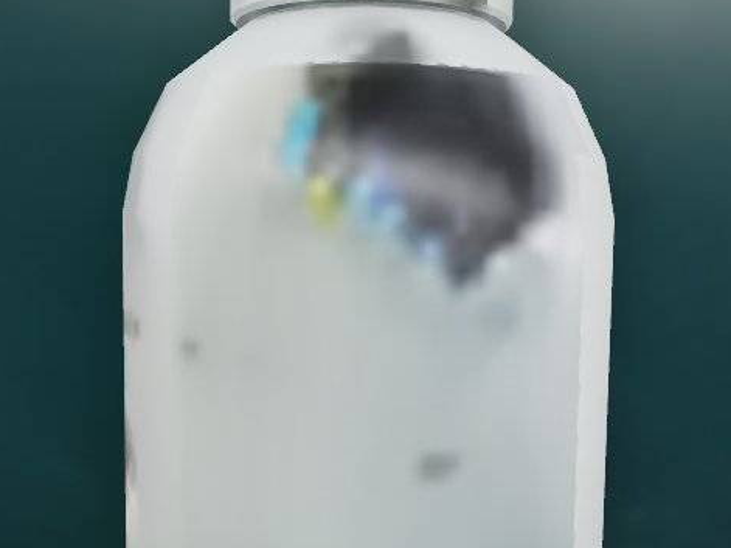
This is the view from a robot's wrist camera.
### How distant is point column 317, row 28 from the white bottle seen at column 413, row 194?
1.8 cm

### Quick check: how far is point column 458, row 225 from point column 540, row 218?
0.7 cm

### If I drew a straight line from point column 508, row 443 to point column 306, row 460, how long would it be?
1.6 cm

